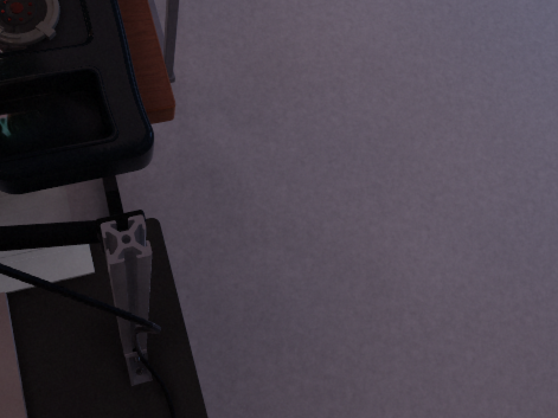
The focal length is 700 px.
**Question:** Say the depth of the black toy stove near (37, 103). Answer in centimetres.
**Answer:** Roughly 67 cm.

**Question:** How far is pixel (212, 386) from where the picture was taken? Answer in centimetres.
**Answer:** Pixel (212, 386) sits about 133 cm away.

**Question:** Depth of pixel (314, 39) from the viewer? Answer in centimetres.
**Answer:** 162 cm, roughly.

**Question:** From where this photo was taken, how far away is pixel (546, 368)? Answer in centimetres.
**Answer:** Around 147 cm.

